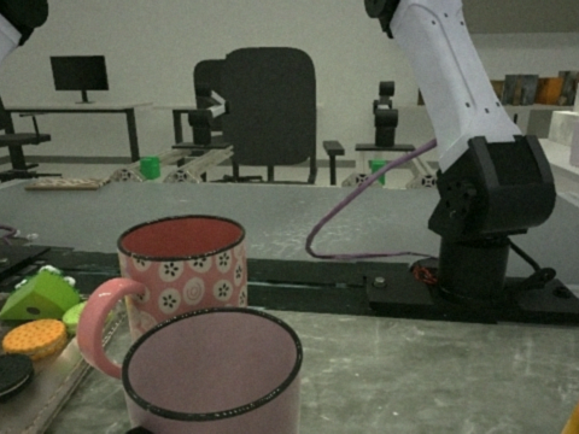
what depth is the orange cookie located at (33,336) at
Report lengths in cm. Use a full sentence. Seen from the camera, the orange cookie located at (33,336) lies at a depth of 35.4 cm.
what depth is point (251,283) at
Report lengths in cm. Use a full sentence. Seen from the camera, point (251,283) lies at a depth of 48.0 cm.
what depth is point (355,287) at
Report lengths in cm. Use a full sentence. Seen from the camera, point (355,287) lies at a depth of 46.8 cm.
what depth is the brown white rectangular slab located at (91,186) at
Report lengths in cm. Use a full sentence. Seen from the camera, the brown white rectangular slab located at (91,186) lies at a depth of 88.0 cm.
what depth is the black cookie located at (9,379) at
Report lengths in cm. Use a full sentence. Seen from the camera, the black cookie located at (9,379) lies at a depth of 30.4 cm.
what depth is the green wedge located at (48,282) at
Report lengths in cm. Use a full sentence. Seen from the camera, the green wedge located at (48,282) lies at a depth of 38.4 cm.
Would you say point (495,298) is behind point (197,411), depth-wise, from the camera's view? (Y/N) Y
